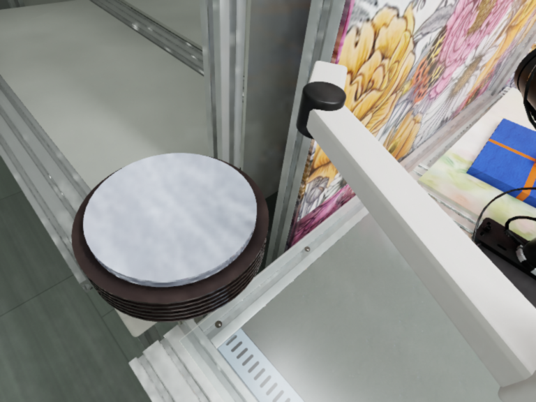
Prompt: I'm curious how wide the pale round disc at (149,200) is. Give it in centimeters.
Response: 17.8

Prompt: Give the depth of the pale round disc at (149,200) relative to the camera. Give it in centimeters.
Response: 35.8

